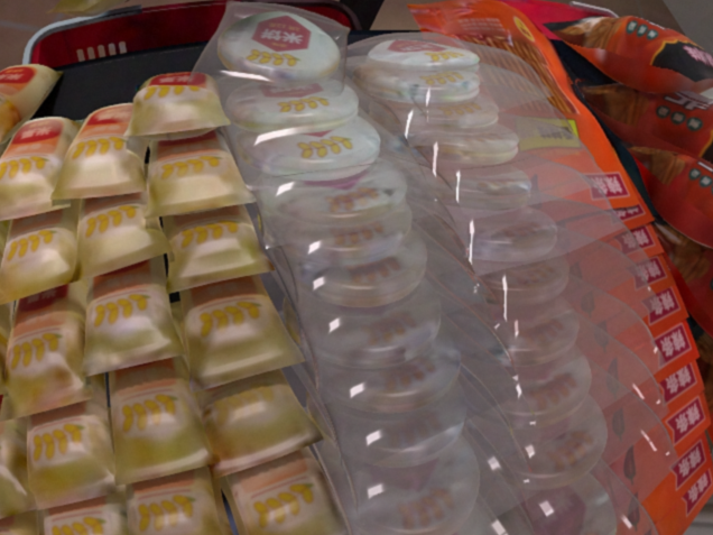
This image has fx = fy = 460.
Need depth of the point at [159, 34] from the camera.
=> About 44.3 cm.
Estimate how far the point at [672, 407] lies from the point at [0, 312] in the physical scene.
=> Straight line: 40.8 cm.
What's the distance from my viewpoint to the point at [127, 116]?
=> Looks like 20.4 cm.
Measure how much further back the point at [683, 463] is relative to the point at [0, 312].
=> By about 10.2 cm.
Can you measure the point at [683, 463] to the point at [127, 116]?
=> About 42.7 cm.
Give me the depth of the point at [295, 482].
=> Approximately 17.0 cm.
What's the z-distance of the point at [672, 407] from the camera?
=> I'd estimate 27.0 cm.
